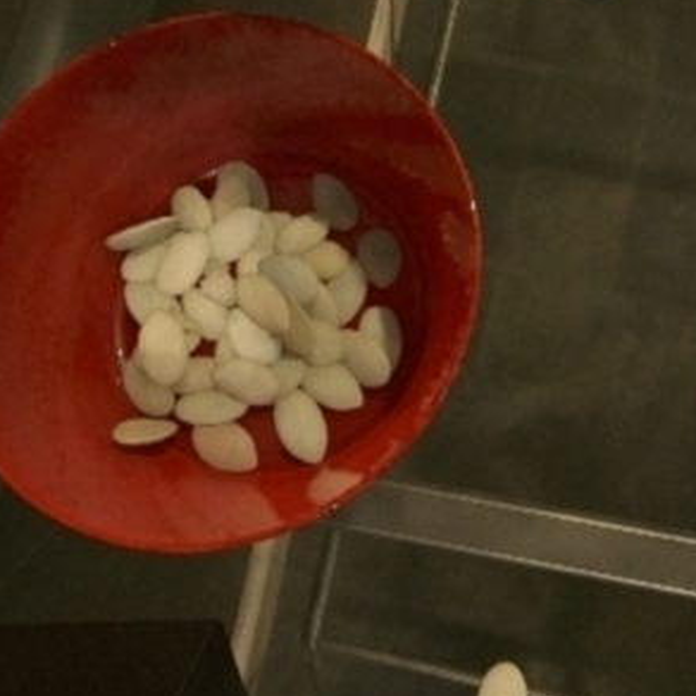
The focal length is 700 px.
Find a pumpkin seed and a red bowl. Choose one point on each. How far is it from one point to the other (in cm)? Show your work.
Pumpkin seed: pixel (156, 358), depth ~ 18.5 cm
Red bowl: pixel (172, 125), depth ~ 18.4 cm
Gap across the image ~ 6.2 cm
Depth gap = 18.5 - 18.4 = 0.1 cm
Total distance = sqrt(gap across the image**2 + depth gap**2) = sqrt(6.2**2 + 0.1**2) = 6.2 cm
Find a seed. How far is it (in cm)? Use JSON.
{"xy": [506, 687], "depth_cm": 16.8}
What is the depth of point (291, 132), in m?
0.193
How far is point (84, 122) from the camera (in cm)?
17.0
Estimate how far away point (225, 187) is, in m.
0.194
